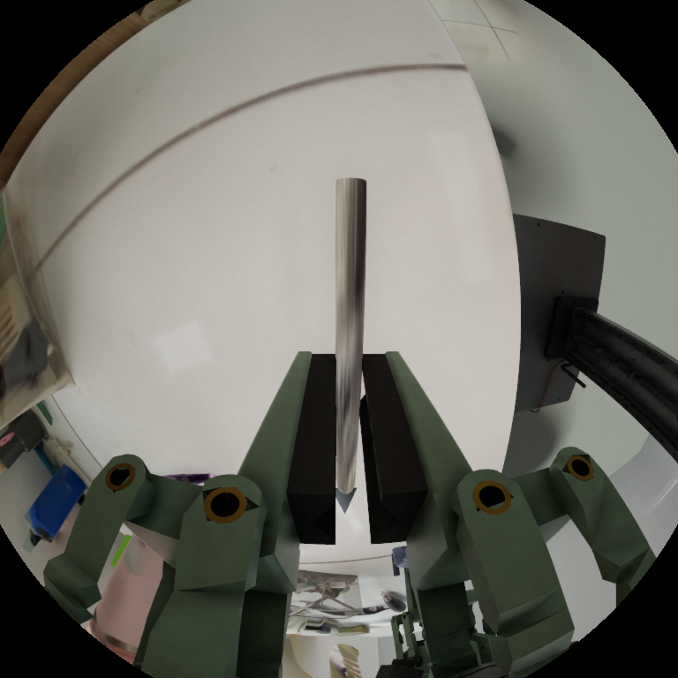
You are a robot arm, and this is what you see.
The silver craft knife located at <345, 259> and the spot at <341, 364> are 3.0 cm apart.
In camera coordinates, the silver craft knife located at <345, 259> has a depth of 6.4 cm.
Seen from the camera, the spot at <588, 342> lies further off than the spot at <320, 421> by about 37.6 cm.
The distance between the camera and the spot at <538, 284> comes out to 49.1 cm.
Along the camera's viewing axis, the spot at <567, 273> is 47.5 cm out.
